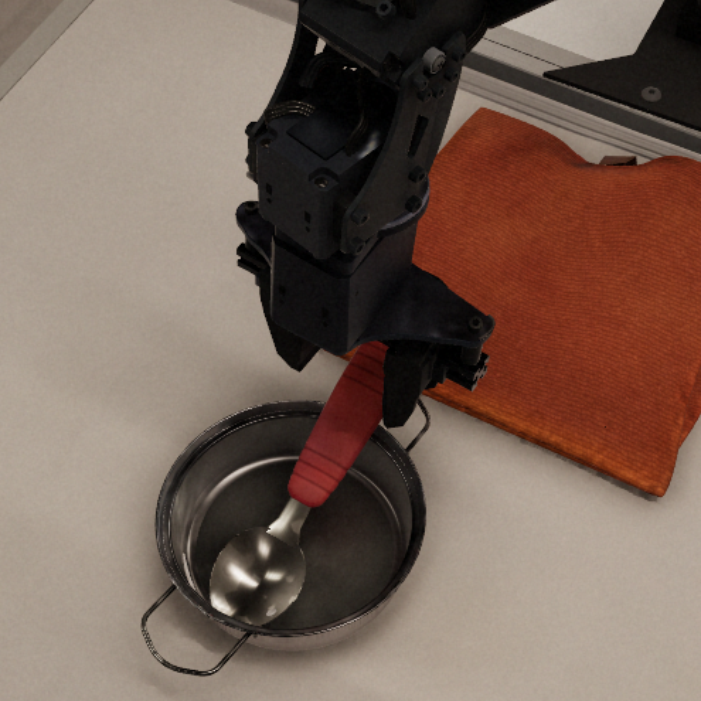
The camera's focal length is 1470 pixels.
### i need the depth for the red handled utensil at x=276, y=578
~0.56 meters

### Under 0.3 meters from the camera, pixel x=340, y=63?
No

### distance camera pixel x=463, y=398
~0.60 meters

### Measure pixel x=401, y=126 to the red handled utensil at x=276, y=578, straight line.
~0.21 meters

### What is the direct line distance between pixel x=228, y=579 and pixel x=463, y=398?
~0.12 meters

